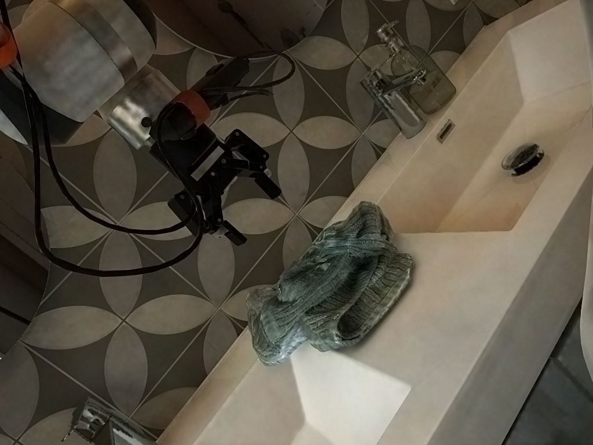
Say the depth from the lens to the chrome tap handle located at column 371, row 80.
869 millimeters
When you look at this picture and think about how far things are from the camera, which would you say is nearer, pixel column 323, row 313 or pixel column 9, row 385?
pixel column 323, row 313
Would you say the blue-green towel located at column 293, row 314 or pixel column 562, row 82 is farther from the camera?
pixel column 562, row 82
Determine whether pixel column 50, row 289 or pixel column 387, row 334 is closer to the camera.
pixel column 387, row 334
